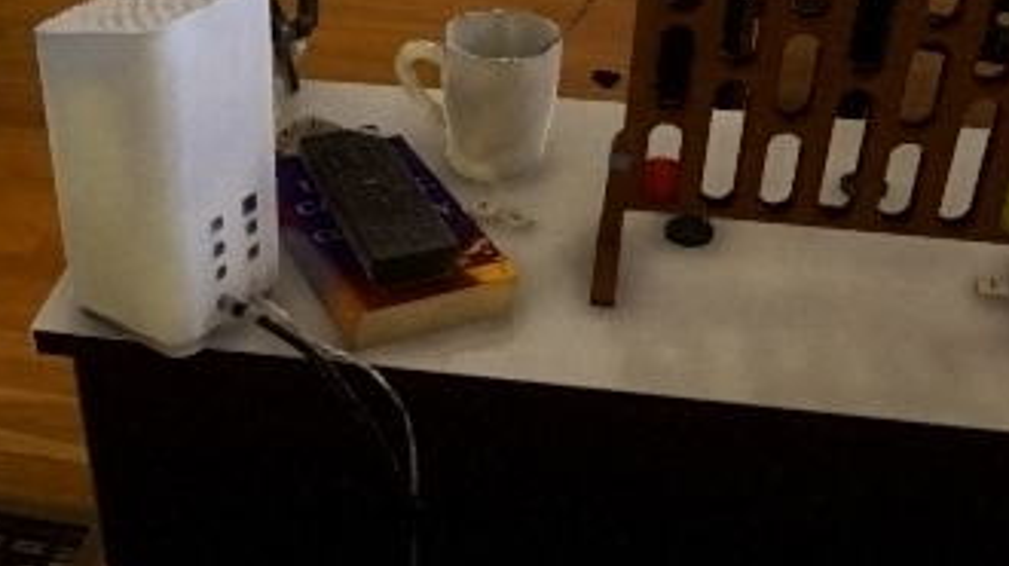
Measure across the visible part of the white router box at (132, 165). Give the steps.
Actual size ≈ 12.7 cm
Edge pixels: (55, 169), (274, 159)
Apparent size = √((274 - 55)² + (169 - 159)²) = 219 px
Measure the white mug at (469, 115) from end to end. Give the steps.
Actual size ≈ 11.6 cm
Edge pixels: (461, 174), (485, 9)
Apparent size = √((485 - 461)² + (174 - 9)²) = 167 px
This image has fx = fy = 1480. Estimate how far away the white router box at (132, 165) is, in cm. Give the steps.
Distance = focal length · actual size / apparent size = 1480 · 12.7 / 219 = 85.8 cm
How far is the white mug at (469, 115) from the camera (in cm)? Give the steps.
Distance = focal length · actual size / apparent size = 1480 · 11.6 / 167 = 102.8 cm
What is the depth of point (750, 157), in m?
0.888
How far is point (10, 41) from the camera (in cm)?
267.7
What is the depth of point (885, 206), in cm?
101.2
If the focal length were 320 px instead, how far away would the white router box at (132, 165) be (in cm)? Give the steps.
Distance = focal length · actual size / apparent size = 320 · 12.7 / 219 = 18.6 cm
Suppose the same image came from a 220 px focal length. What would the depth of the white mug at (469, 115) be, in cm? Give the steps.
Distance = focal length · actual size / apparent size = 220 · 11.6 / 167 = 15.3 cm
